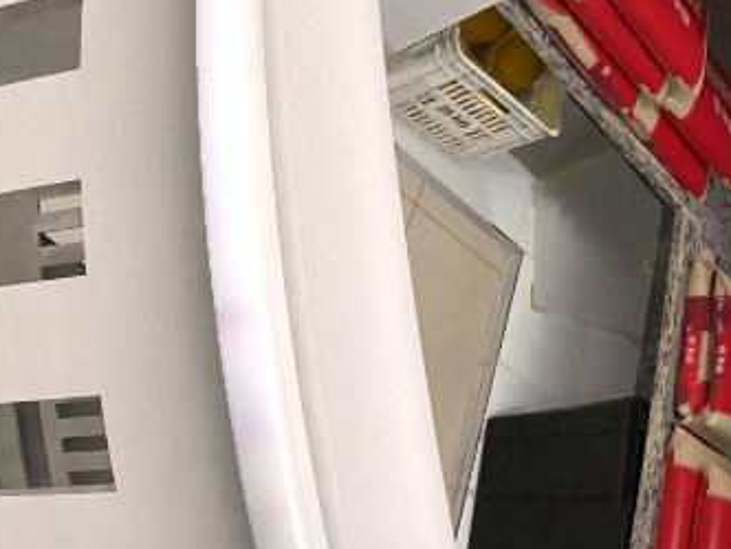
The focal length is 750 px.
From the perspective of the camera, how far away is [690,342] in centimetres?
146.3

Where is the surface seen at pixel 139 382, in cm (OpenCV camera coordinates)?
(-2.1, 1.0, 6.8)

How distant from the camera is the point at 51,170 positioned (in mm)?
71

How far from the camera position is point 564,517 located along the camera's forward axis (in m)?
1.503

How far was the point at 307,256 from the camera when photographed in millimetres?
75

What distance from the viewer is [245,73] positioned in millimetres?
61

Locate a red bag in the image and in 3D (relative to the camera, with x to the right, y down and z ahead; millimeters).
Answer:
(690, 336), at (677, 139, 1471)

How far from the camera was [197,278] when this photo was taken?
6.8 cm

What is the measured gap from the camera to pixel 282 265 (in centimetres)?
7.0

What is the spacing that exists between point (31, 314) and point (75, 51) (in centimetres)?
42.9

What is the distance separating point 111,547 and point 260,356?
0.029m

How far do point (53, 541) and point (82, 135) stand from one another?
3.9 centimetres

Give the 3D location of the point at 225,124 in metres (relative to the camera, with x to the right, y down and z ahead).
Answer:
(-0.011, -0.012, 0.058)

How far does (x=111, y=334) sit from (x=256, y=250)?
0.020 m

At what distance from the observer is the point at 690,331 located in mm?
1476
